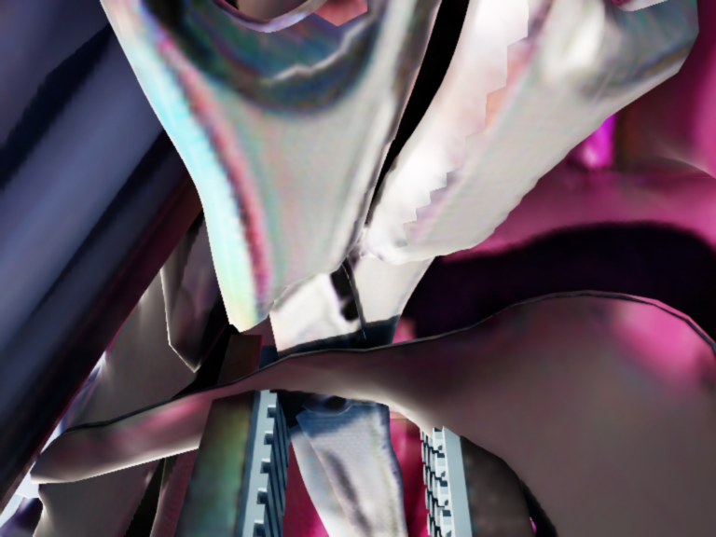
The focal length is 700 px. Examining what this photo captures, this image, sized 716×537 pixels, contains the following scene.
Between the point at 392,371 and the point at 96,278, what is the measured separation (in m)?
0.043

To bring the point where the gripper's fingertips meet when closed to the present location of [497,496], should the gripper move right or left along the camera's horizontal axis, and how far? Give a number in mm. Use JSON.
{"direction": "right", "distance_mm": 17}

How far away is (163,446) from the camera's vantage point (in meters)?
0.103

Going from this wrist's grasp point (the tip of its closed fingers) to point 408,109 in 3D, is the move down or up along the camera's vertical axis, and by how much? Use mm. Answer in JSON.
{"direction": "up", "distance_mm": 45}

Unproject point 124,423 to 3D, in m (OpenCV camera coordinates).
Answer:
(-0.032, 0.021, 0.096)

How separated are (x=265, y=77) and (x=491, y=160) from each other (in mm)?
25

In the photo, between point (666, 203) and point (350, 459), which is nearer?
point (666, 203)

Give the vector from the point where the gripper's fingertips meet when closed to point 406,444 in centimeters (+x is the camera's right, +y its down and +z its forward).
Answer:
(1.3, 2.7, 7.8)

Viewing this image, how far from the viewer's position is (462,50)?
70 mm

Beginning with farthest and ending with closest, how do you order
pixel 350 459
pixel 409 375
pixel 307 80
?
1. pixel 350 459
2. pixel 409 375
3. pixel 307 80

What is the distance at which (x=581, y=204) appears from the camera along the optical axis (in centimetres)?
9.5

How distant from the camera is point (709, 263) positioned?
0.276ft

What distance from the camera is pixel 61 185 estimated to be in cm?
8.7

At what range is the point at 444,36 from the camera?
0.334ft

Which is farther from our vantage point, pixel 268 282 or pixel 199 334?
pixel 199 334

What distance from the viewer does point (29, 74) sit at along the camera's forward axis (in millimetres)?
77

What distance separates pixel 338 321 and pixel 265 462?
21 millimetres

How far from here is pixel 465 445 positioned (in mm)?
91

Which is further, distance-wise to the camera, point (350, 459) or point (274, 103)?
point (350, 459)

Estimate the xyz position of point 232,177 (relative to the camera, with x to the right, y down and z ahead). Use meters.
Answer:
(-0.013, -0.010, 0.074)

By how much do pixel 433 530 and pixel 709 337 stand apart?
0.049 meters

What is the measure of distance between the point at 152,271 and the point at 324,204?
4.7 centimetres

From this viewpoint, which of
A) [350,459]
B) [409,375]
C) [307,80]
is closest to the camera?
[307,80]

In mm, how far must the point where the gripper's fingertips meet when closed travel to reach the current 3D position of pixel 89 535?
158

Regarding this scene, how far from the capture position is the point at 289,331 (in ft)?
0.312

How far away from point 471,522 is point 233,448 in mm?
31

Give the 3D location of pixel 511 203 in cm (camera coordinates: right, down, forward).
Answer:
(1.7, -0.7, 7.8)
